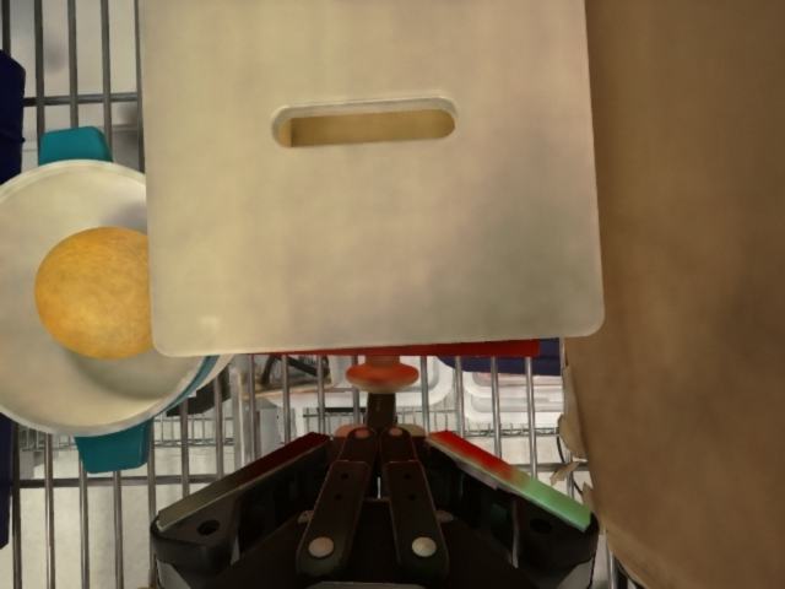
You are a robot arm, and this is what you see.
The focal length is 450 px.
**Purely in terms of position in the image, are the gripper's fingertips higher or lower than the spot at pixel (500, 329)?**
The gripper's fingertips are lower in the image.

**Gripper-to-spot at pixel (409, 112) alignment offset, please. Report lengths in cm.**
The end effector points straight at the spot at pixel (409, 112) after shifting 1.4 cm right and 13.9 cm up.

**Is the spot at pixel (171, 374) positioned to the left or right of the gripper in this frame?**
With the gripper as reference, the spot at pixel (171, 374) sits to the left.

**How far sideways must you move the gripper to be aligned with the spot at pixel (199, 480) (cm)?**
Laterally, the spot at pixel (199, 480) lies away from the gripper tips by 10.7 cm left.

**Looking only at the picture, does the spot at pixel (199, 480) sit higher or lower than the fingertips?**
The spot at pixel (199, 480) is lower in the picture.

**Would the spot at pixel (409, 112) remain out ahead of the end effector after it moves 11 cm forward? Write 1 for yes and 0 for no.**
0

